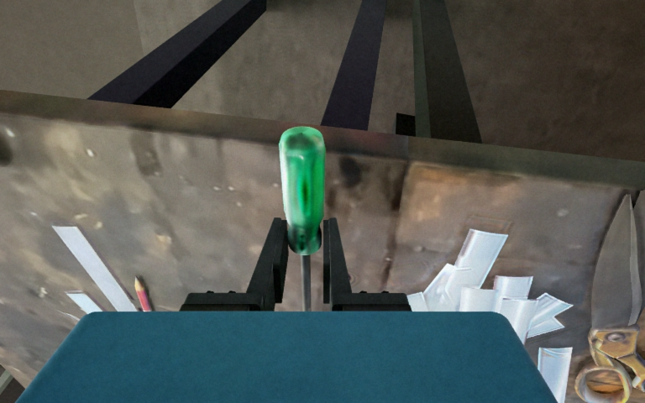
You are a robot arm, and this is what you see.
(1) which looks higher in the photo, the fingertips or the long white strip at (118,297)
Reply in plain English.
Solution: In the photo, the fingertips appear higher than the long white strip at (118,297).
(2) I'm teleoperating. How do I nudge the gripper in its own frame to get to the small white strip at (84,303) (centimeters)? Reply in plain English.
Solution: Using the gripper's own axes, the move from the fingertips to the small white strip at (84,303) is 23 centimeters left, 15 centimeters down and 12 centimeters forward.
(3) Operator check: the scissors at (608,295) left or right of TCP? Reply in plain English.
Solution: Aligning the TCP with the scissors at (608,295) requires a shift to the right.
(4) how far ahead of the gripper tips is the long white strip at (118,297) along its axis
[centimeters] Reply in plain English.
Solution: Measured along the approach axis, the fingertips are short of the long white strip at (118,297) by 11 centimeters.
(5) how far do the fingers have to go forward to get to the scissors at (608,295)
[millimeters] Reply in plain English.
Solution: The gripper's remaining advance to be level with the scissors at (608,295) is 18 millimeters.
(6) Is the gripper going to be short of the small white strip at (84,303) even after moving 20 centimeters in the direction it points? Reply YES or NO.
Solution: NO.
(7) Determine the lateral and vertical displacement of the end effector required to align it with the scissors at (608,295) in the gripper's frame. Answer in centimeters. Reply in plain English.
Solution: In the end effector's frame, pointing the fingers straight at the scissors at (608,295) calls for a shift of 19 centimeters right and 5 centimeters down.
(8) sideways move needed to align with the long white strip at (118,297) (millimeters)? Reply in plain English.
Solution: Relative to the jaws, the side-to-side position of the long white strip at (118,297) is 183 millimeters left.
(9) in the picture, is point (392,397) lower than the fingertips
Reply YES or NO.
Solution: YES.
